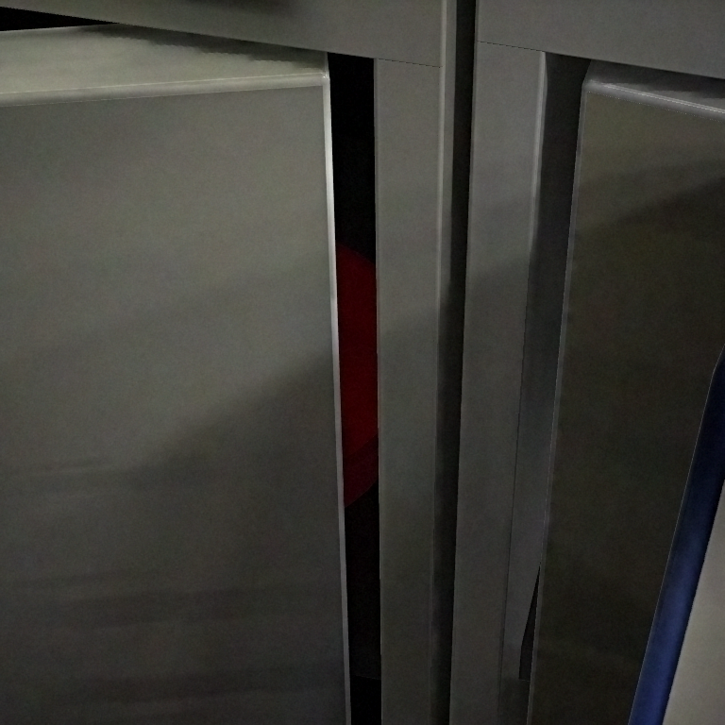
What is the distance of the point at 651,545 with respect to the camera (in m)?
0.58

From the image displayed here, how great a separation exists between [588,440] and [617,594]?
2.55 inches

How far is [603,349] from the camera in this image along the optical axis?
1.716 feet

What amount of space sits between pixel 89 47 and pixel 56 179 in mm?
31

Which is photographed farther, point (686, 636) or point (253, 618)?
point (253, 618)

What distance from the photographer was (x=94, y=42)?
1.530ft

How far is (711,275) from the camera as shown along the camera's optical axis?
0.49 metres

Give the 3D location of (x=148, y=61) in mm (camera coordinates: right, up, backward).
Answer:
(-45, 63, -463)

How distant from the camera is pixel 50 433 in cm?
54.6

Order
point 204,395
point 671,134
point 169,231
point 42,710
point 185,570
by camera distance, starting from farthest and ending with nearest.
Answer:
1. point 42,710
2. point 185,570
3. point 204,395
4. point 169,231
5. point 671,134

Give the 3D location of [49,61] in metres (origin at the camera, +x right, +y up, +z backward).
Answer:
(-0.066, 0.063, -0.463)

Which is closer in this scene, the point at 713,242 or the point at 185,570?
the point at 713,242

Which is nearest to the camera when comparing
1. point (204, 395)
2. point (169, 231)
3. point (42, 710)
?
point (169, 231)

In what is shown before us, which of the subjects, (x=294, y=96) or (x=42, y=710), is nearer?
(x=294, y=96)

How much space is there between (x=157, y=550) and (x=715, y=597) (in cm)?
21.4

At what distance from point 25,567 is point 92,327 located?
10.0 centimetres

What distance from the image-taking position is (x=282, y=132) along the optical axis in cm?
47.2

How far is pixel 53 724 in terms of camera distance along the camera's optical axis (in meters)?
0.65

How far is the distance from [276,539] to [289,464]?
3.3 cm

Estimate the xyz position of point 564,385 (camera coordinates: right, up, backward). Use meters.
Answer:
(0.049, -0.006, -0.538)

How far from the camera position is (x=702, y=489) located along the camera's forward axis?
1.316 ft

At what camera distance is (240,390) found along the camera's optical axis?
0.54 metres

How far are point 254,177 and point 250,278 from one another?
0.110 feet
